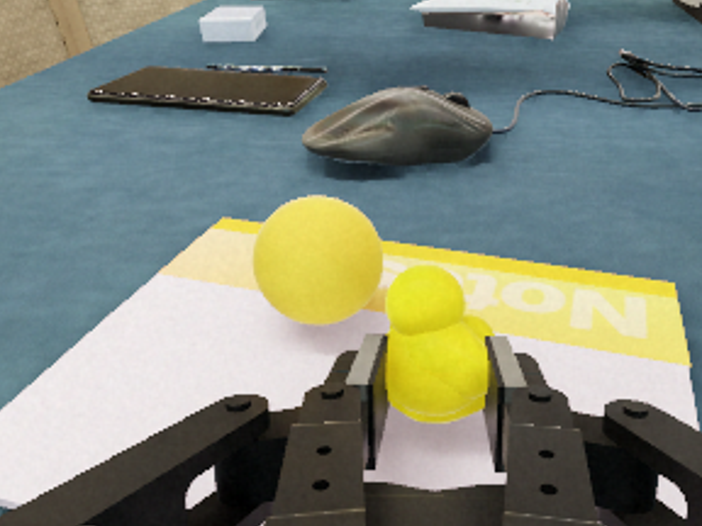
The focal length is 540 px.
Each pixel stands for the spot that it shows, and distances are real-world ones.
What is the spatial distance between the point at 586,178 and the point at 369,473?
22.1 cm

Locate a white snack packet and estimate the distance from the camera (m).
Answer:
[515,15], 0.565 m

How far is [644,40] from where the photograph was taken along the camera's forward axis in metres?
0.543

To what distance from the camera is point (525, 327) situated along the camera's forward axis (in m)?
0.189

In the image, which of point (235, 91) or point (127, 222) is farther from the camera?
point (235, 91)

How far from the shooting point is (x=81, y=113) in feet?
1.420

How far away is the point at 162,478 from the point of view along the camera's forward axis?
9.1cm

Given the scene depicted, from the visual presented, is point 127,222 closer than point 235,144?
Yes

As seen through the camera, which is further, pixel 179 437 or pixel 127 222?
pixel 127 222

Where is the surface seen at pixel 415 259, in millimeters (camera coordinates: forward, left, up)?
(231, -29, 1)

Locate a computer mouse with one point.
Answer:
(461, 127)

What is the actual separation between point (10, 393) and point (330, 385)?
13.5 centimetres

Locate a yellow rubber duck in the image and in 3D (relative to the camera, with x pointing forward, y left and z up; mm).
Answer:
[435,376], at (141, -23, -30)

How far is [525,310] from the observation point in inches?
7.76

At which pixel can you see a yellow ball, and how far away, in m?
(325, 239), 0.174 m

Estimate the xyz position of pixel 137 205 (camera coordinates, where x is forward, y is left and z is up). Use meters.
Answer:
(0.304, 0.109, 0.029)

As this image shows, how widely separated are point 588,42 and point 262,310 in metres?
0.503

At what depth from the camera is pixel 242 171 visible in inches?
13.02

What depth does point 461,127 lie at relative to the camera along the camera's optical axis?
0.306 m

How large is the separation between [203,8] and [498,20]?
1.340 feet

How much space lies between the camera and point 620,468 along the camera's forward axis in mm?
98

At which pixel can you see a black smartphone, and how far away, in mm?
(279, 96), 415 mm
